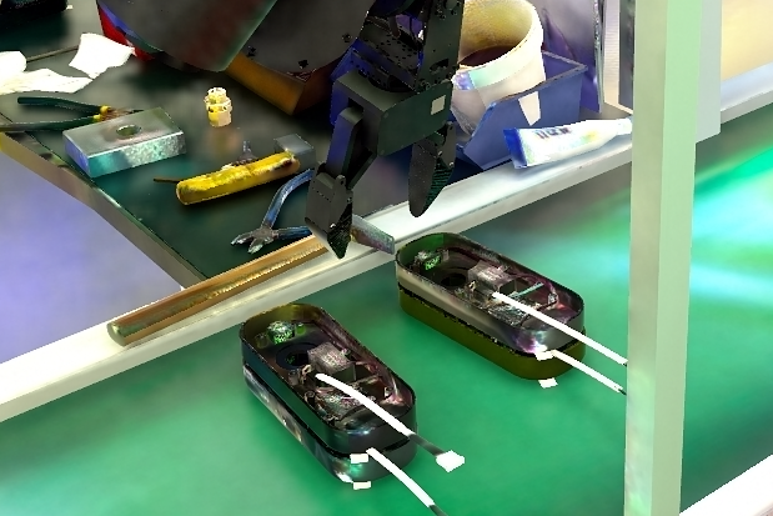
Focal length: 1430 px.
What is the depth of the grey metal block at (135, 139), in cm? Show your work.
Real size ≈ 11.3 cm
Edge pixels: (71, 156), (179, 128)
Apparent size = √((179 − 71)² + (156 − 128)²) = 112 px
Depth = focal length × real size ÷ apparent size = 1430 × 11.3 ÷ 112 = 144.3 cm
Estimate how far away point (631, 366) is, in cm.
81.5
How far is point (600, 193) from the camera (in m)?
1.405
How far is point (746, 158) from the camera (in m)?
1.469
